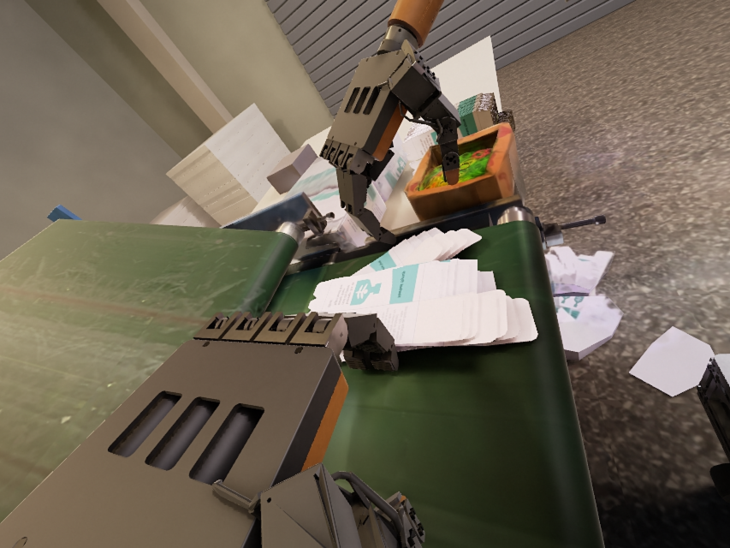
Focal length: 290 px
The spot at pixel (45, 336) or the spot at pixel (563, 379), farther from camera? The spot at pixel (45, 336).
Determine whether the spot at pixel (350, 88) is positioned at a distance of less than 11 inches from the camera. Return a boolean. False
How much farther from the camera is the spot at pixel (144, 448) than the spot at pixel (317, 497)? About 1.8 inches.
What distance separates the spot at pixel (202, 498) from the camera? About 4.5 inches.
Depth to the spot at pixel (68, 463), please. About 5.7 inches.
